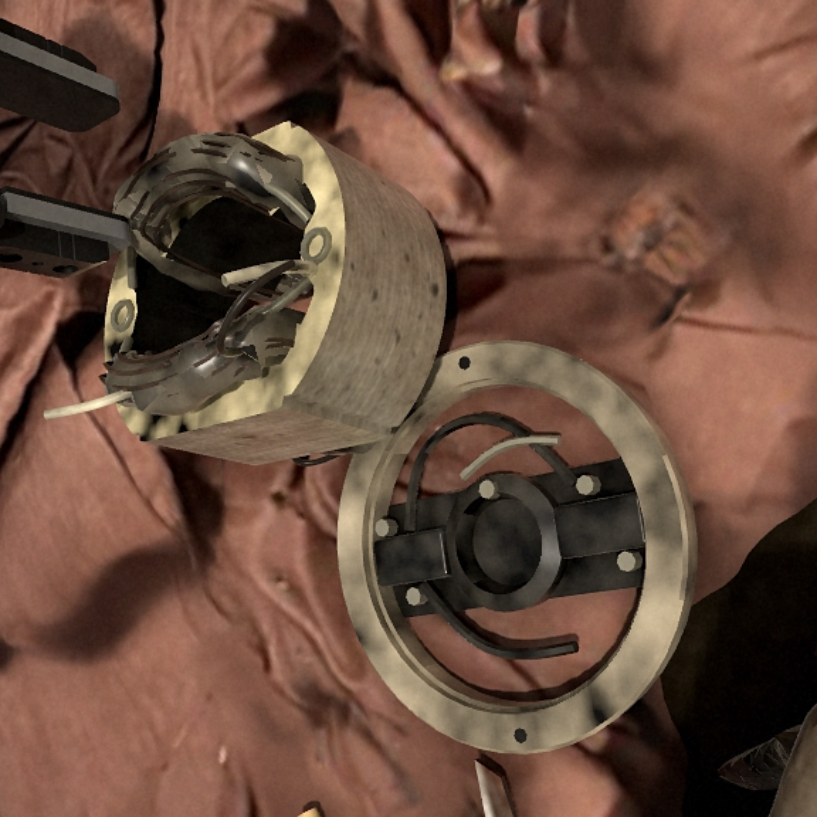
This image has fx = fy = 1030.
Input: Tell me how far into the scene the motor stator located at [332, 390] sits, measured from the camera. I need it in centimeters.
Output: It's roughly 25.3 centimeters from the lens.
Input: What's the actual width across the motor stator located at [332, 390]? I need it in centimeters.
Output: Probably around 9.5 centimeters.
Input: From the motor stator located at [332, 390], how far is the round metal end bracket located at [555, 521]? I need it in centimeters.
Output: approx 6.9 centimeters
